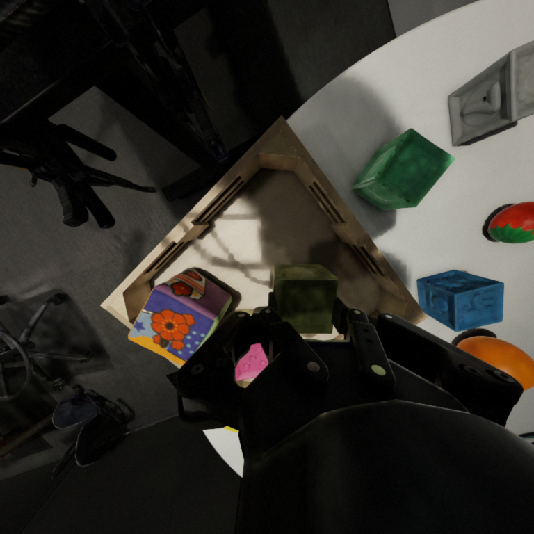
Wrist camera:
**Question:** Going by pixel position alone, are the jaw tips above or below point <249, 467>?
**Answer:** In the photo, the jaw tips are above point <249, 467>.

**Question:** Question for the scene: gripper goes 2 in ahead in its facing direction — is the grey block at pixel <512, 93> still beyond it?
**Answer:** no

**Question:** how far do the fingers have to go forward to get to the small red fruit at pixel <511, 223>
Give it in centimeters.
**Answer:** 5.1 cm along the approach axis.

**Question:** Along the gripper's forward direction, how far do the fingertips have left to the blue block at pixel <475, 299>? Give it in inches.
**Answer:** Close to 1.2 in.

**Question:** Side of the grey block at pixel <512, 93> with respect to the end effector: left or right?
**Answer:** The grey block at pixel <512, 93>? right.

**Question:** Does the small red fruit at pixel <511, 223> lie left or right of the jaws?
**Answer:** Right, judging by the image.

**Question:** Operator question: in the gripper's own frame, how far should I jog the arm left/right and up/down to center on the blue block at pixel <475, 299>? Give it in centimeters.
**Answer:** Move the gripper 21.2 cm right and 1.2 cm down.

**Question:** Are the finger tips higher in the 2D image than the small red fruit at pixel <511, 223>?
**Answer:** No.

